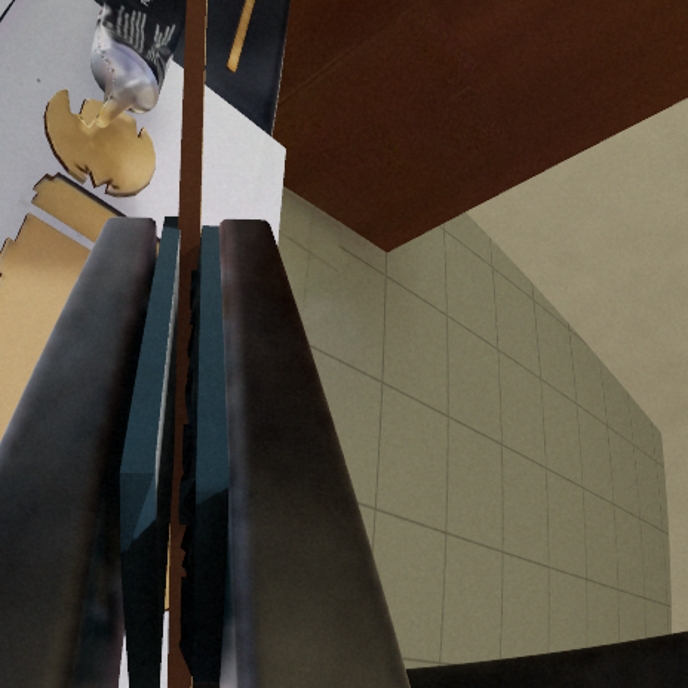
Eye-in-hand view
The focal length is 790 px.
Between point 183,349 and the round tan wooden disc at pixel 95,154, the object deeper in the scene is the round tan wooden disc at pixel 95,154.
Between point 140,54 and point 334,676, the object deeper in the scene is point 140,54.
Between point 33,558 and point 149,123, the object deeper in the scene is point 149,123.
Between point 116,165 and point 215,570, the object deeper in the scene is point 116,165.
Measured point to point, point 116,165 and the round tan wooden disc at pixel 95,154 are 10 mm apart.
